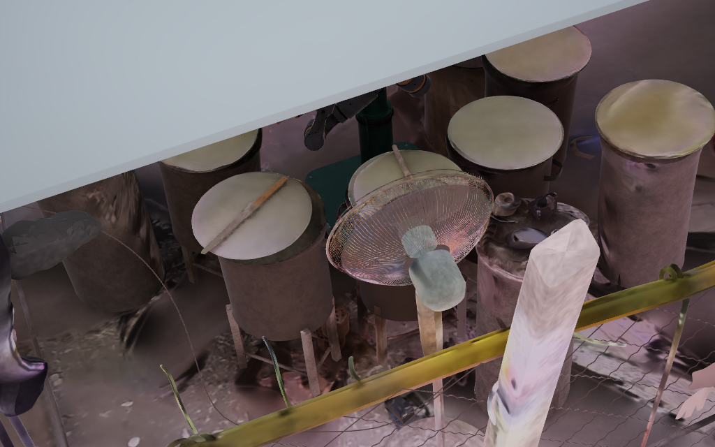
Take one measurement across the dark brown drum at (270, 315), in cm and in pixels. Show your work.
True span ≈ 39.1 cm
Edges: (229, 322), (334, 305)
Span in the image = √((334 - 229)² + (322 - 305)²) = 106 px
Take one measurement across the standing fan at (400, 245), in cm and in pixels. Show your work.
True span ≈ 36.3 cm
Edges: (337, 219), (460, 270)
Span in the image = √((460 - 337)² + (270 - 219)²) = 133 px
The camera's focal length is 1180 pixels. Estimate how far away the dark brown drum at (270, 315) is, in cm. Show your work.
Distance from the camera = focal length × true span / span in the image = 1180 × 39.1 / 106 = 435.3 cm
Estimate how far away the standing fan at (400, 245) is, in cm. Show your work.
Distance from the camera = focal length × true span / span in the image = 1180 × 36.3 / 133 = 322.1 cm
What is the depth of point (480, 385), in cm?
419.4
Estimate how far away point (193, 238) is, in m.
4.40
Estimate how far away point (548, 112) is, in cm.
417.5
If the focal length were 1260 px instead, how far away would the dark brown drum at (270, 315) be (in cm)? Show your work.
Distance from the camera = focal length × true span / span in the image = 1260 × 39.1 / 106 = 464.8 cm
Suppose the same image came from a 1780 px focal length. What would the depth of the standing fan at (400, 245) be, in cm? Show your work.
Distance from the camera = focal length × true span / span in the image = 1780 × 36.3 / 133 = 485.8 cm
